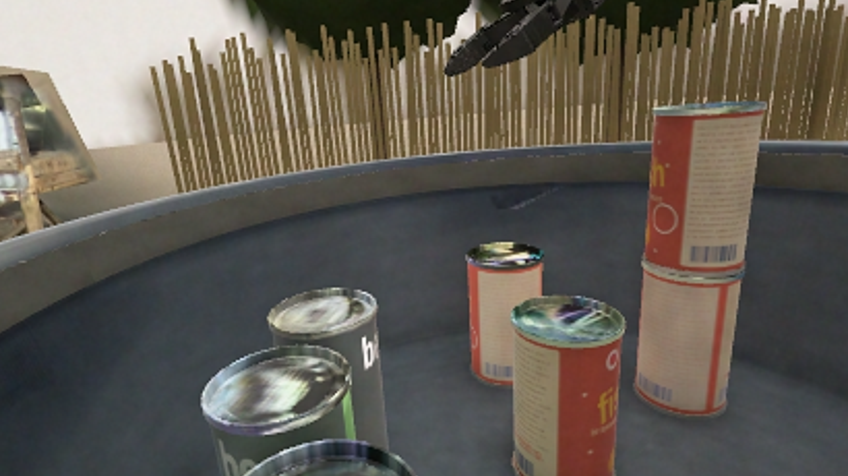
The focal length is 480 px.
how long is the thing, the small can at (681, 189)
3.5 inches
